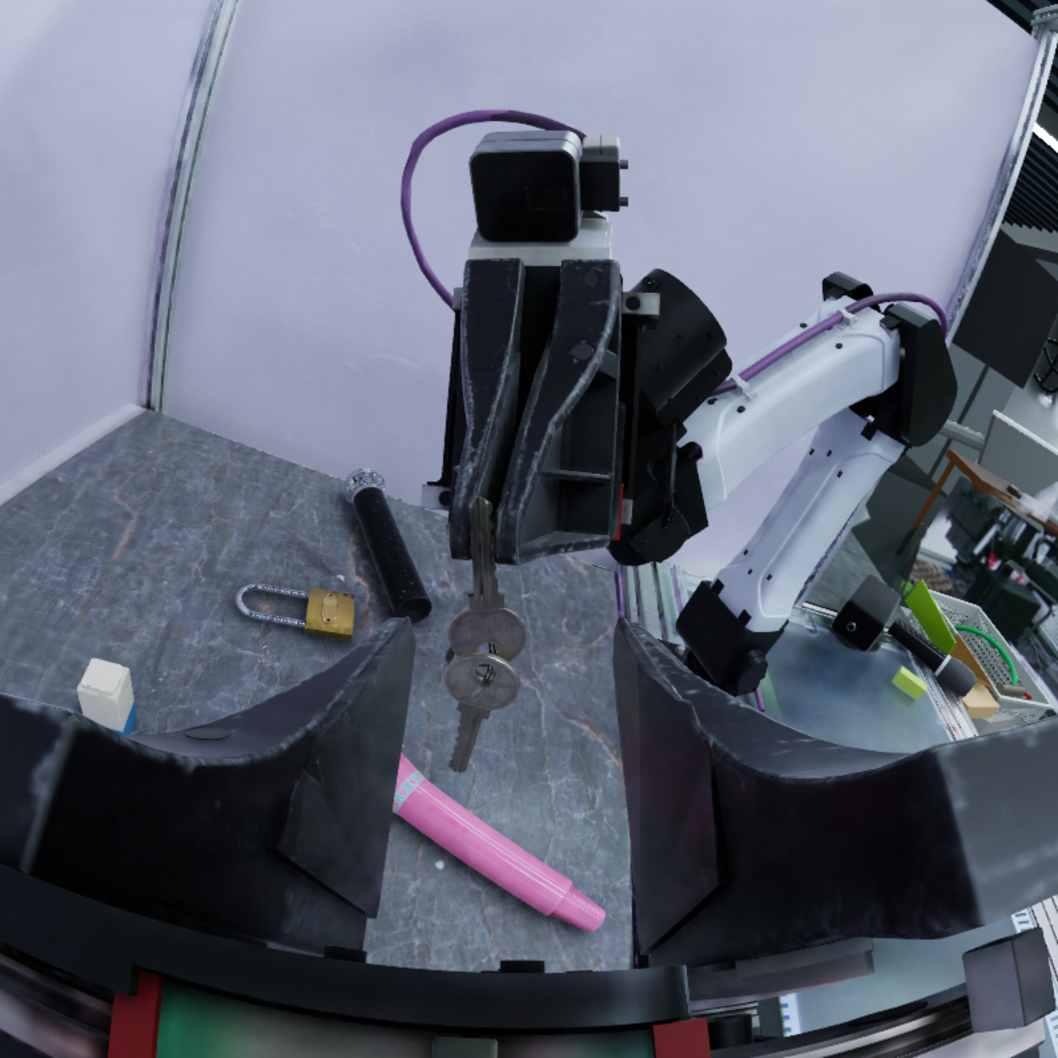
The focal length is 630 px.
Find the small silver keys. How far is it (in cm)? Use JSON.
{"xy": [474, 703], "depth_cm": 15.7}
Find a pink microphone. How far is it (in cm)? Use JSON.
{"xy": [483, 844], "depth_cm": 38.4}
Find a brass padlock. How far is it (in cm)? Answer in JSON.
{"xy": [325, 607], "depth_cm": 56.3}
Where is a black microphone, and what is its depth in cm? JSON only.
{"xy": [398, 572], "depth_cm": 61.2}
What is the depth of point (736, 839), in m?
0.061
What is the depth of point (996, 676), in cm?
98.1
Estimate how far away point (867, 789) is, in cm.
3.6
